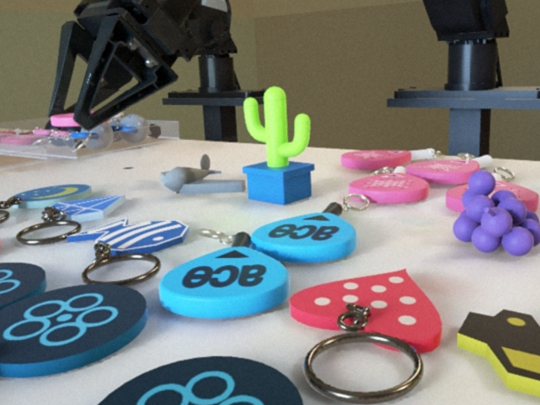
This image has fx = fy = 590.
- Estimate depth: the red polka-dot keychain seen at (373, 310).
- About 17.3 cm
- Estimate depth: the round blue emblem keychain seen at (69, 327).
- About 17.3 cm
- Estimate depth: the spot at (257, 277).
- About 19.5 cm
